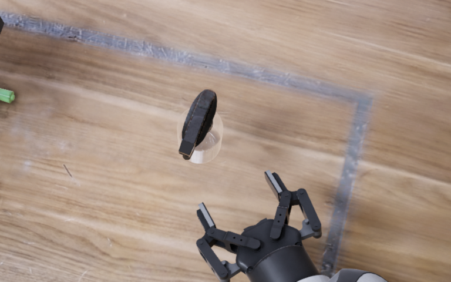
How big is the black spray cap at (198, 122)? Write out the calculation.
Physical size ≈ 9.4 cm
Opposite edges: (184, 159), (212, 89)
Apparent size = √((212 - 184)² + (159 - 89)²) = 75 px
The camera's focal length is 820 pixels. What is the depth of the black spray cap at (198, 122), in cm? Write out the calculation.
Distance = focal length · physical size / apparent size = 820 · 9.4 / 75 = 102.8 cm
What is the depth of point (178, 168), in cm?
114.4
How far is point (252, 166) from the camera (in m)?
1.148
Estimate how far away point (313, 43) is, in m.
1.193
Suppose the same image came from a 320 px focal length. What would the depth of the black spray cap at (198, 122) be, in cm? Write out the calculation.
Distance = focal length · physical size / apparent size = 320 · 9.4 / 75 = 40.1 cm
